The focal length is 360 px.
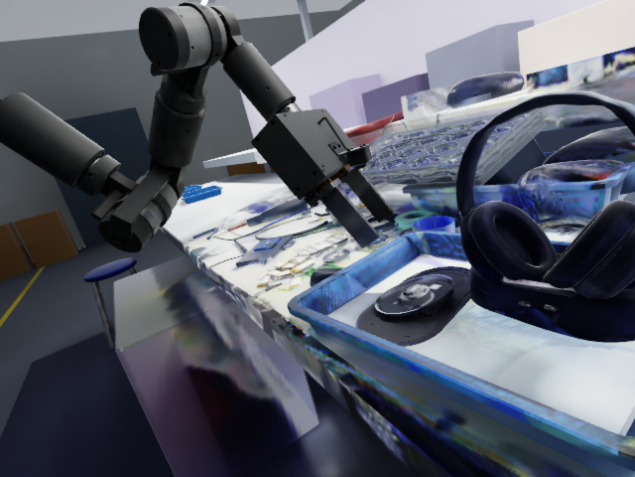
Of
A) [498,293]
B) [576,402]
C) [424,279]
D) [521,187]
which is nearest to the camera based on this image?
[576,402]

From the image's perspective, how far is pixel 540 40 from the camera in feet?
3.244

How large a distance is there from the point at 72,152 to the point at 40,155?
4.0 centimetres

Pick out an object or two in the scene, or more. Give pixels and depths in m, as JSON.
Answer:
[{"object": "black headphones", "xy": [613, 241], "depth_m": 0.280}]

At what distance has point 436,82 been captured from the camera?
131.1 centimetres

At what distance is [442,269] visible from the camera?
0.484 metres

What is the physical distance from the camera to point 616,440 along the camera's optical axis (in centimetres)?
18.9

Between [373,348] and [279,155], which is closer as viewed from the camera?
[373,348]

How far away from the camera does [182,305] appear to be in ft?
3.584

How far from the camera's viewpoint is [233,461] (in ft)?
3.675

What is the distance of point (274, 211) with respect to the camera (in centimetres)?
110.8

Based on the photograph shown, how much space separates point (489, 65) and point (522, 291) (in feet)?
3.425

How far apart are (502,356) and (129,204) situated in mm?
485

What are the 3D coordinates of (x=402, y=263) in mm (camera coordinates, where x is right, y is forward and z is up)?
(129, 544, -39)

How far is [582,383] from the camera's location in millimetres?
268

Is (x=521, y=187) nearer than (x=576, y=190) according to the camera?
No

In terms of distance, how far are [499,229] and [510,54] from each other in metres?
1.011

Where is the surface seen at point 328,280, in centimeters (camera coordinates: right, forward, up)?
(1.5, 46.7, -5.5)
